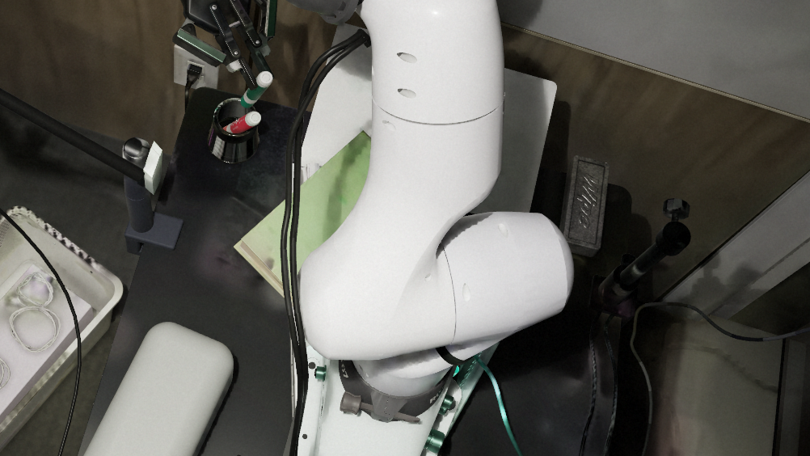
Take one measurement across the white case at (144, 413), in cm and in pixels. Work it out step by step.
Real size ≈ 10.9 cm
Edges: (113, 398), (204, 441)
Size in pixels = sqrt((204 - 113)^2 + (441 - 398)^2) = 101 px
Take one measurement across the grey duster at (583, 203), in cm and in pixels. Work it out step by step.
Real size ≈ 13.0 cm
Edges: (578, 253), (589, 157)
Size in pixels = sqrt((589 - 578)^2 + (253 - 157)^2) = 97 px
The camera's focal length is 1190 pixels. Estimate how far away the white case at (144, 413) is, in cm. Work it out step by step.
Distance from the camera = focal length * real size / size in pixels = 1190 * 10.9 / 101 = 128.4 cm
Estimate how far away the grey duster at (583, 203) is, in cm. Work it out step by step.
Distance from the camera = focal length * real size / size in pixels = 1190 * 13.0 / 97 = 159.5 cm
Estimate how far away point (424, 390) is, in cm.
119.8
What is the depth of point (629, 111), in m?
1.904
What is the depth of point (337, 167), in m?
1.440
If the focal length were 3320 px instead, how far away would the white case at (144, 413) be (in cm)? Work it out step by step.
Distance from the camera = focal length * real size / size in pixels = 3320 * 10.9 / 101 = 358.3 cm
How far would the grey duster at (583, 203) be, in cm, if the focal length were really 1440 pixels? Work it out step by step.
Distance from the camera = focal length * real size / size in pixels = 1440 * 13.0 / 97 = 193.0 cm
